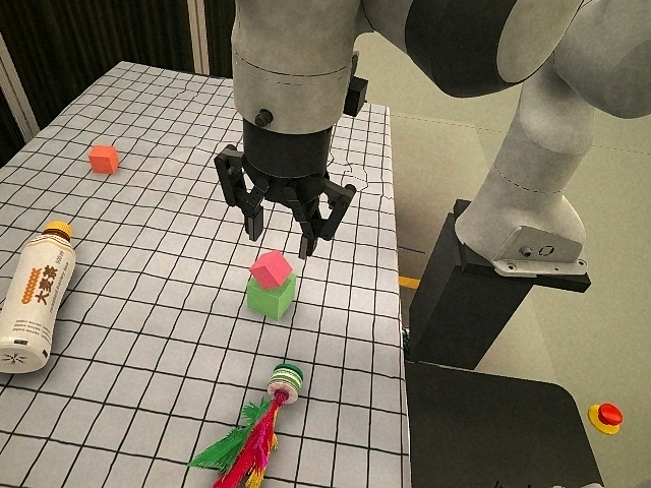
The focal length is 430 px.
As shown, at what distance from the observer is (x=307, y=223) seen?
16.36 inches

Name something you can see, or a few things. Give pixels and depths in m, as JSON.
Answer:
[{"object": "white drink bottle", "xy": [17, 320], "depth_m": 0.480}, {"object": "orange cube", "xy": [109, 157], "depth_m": 0.759}, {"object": "green cube", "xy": [260, 302], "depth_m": 0.582}, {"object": "pink cube", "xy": [275, 276], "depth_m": 0.542}, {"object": "feathered shuttlecock", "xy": [234, 447], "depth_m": 0.436}]

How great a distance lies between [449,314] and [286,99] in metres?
0.623

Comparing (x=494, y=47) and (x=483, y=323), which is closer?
(x=494, y=47)

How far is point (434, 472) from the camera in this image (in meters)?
0.959

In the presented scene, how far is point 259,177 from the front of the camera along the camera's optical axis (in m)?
0.386

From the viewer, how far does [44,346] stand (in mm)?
485

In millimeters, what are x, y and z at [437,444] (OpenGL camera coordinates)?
(264, -472, -1004)

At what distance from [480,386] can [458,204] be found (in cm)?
57.7

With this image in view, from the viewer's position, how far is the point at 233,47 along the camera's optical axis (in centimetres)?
29.6

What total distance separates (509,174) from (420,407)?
0.673 meters

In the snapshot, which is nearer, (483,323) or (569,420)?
(483,323)

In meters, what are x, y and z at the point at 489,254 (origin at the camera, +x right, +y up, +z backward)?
(0.267, -0.017, -0.695)

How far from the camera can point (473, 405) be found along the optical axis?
108.5 centimetres

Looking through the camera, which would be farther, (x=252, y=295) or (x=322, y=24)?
(x=252, y=295)

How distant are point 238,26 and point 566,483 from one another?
1.149m

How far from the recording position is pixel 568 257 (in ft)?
2.295

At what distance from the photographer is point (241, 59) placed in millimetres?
290
